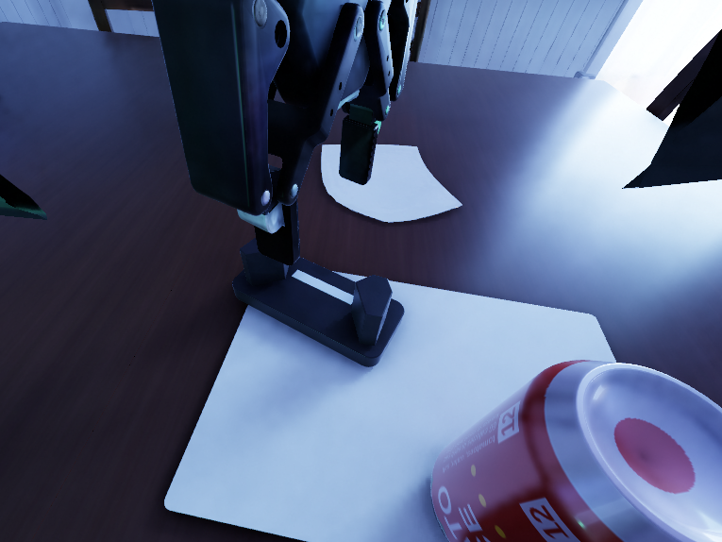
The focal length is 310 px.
What is the Euclidean distance between the black rectangular block located at <332, 305> and the red juice can located at <561, 482> in millimetres?
179
What distance is the red juice can located at <561, 482> from the camera at in millimetres?
88
How far is the black rectangular block located at <332, 305> from me, looking through this camera in millimetres?
246
How far away from the viewer does point <121, 398> sit in millimetres?
189
